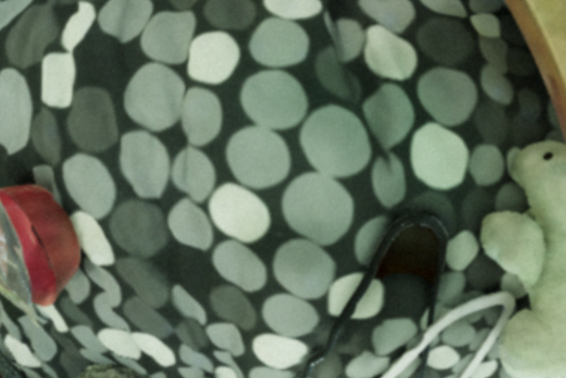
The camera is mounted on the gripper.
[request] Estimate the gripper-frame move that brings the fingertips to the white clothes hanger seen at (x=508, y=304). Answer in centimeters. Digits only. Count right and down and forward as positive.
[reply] 19.1, 4.4, 6.8
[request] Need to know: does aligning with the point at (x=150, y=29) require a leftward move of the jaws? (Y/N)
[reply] Y.
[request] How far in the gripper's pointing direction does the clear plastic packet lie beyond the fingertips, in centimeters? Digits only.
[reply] 9.1
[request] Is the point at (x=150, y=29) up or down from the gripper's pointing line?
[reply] up
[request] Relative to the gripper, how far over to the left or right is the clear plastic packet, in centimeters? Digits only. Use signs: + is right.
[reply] -18.5
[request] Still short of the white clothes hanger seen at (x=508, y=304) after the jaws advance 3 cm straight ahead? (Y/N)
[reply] Y.
